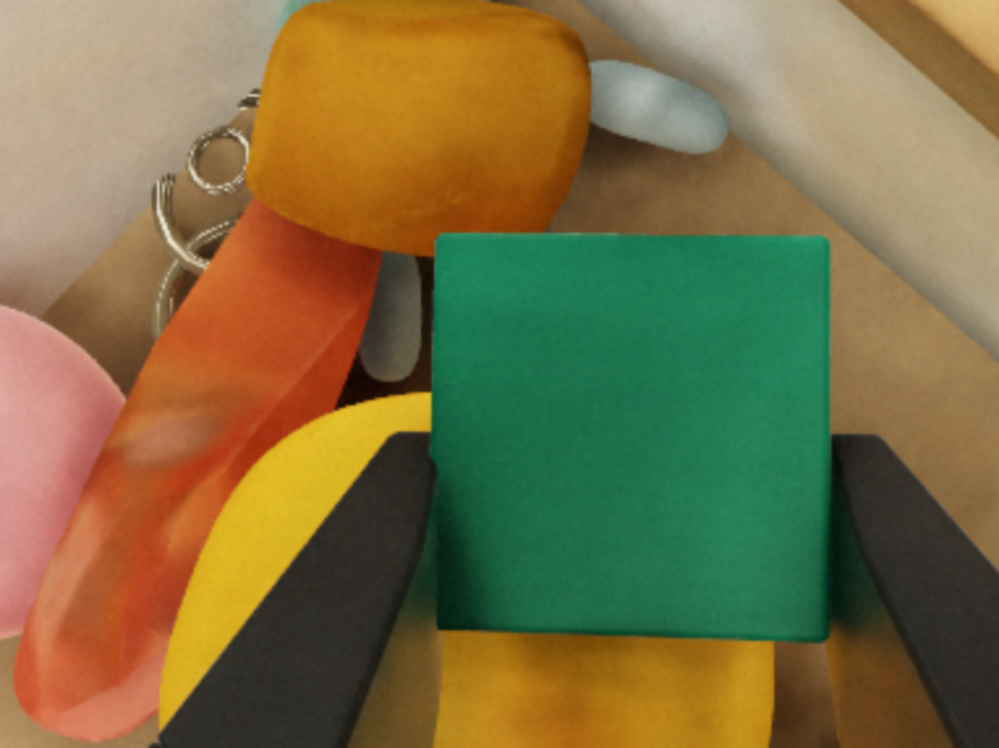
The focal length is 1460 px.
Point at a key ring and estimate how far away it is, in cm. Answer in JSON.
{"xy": [166, 200], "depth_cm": 21.2}
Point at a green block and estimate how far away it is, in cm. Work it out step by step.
Location: (673, 372)
Endpoints: (431, 434), (831, 439)
Apparent size = √((831 - 431)² + (439 - 434)²) = 400 px
Real size ≈ 2.9 cm
Distance = focal length × real size / apparent size = 1460 × 2.9 / 400 = 10.6 cm
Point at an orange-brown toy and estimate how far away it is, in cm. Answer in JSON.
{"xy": [375, 82], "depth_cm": 17.0}
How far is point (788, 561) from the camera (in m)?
0.104
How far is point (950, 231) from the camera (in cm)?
16.0
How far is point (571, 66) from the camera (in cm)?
18.1
